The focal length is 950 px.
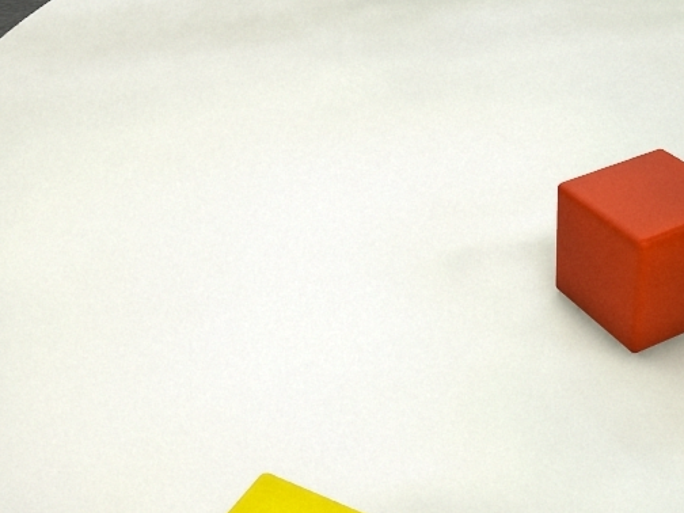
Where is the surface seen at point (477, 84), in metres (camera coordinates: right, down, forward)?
(0.078, -0.099, 0.550)

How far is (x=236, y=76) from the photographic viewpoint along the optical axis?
0.596 metres

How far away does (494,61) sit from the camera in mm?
574

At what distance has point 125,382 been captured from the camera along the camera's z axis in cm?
36.5

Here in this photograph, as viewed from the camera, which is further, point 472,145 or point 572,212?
point 472,145

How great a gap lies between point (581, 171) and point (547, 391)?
156 mm

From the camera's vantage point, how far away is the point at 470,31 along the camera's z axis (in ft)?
2.023

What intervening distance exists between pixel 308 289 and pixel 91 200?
146 millimetres

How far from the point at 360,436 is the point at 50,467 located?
10.8cm

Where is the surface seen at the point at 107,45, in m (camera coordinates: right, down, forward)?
(-0.163, -0.147, 0.664)

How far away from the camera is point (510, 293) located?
385mm

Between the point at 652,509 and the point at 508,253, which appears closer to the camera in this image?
the point at 652,509

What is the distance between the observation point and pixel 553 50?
57.8 centimetres

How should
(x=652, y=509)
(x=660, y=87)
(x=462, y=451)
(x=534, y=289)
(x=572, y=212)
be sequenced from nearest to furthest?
(x=652, y=509), (x=462, y=451), (x=572, y=212), (x=534, y=289), (x=660, y=87)

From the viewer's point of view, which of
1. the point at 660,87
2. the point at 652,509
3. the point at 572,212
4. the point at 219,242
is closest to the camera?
the point at 652,509

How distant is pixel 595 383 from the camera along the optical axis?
1.107 ft

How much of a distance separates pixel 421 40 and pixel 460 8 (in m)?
0.058

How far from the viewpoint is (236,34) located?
0.656 metres

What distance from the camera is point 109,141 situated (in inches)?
21.18

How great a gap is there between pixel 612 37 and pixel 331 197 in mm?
237

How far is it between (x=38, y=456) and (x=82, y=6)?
0.492 meters

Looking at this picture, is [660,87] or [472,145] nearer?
[472,145]

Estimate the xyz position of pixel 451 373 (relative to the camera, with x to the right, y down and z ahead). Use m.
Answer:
(0.040, 0.043, 0.350)
